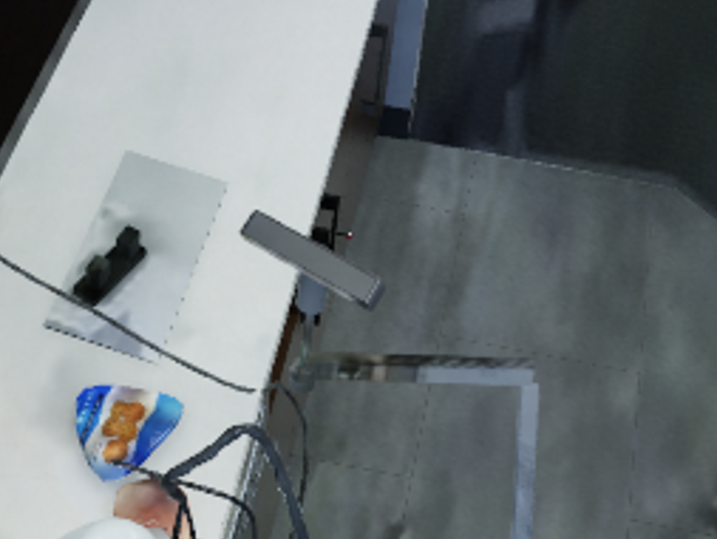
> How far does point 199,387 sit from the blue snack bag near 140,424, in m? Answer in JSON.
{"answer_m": 0.14}
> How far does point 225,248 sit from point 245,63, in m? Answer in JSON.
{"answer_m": 0.54}
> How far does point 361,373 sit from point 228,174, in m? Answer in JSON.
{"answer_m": 1.10}
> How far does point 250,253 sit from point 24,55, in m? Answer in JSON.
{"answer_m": 0.83}
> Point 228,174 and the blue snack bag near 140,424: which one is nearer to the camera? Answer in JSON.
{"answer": "blue snack bag near 140,424"}
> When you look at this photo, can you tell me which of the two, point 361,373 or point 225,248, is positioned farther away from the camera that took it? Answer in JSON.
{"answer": "point 225,248"}
